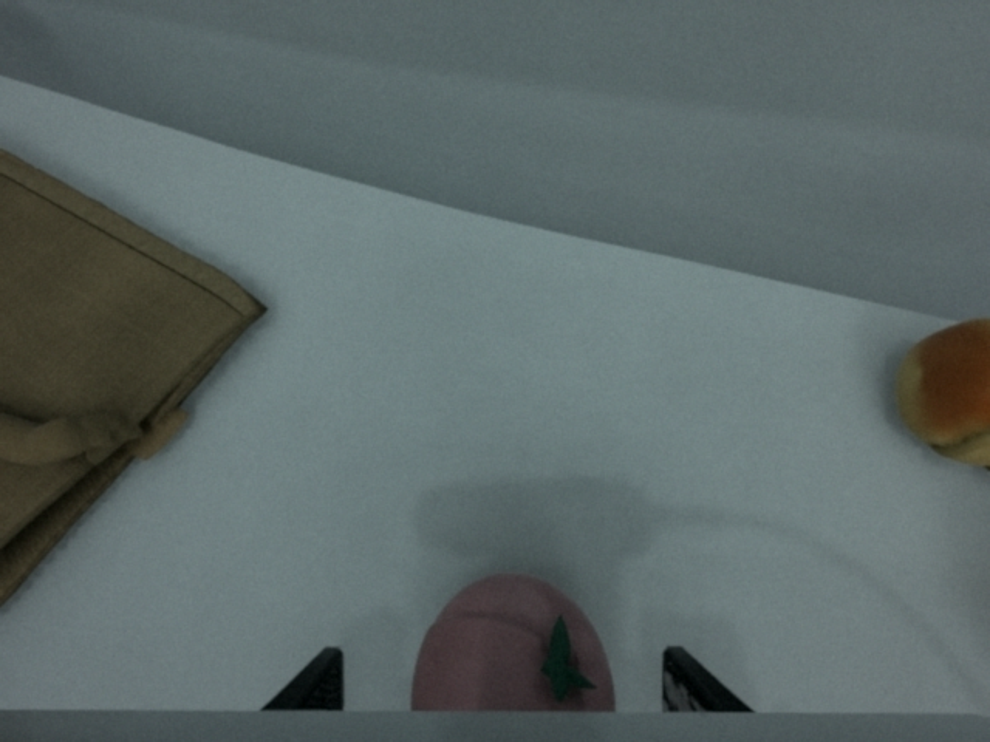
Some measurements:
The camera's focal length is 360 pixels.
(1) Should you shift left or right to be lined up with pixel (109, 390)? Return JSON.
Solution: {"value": "left"}
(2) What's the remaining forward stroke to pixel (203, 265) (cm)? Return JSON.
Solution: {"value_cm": 8.5}
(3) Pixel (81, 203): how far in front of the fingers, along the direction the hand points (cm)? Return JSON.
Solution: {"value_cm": 9.6}
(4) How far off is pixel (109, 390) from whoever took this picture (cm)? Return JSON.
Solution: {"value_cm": 16.4}
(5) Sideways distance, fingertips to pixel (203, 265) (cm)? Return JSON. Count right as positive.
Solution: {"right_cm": -15.7}
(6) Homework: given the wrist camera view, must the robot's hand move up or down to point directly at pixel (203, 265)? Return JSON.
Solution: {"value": "up"}
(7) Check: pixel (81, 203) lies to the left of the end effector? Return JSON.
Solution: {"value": true}
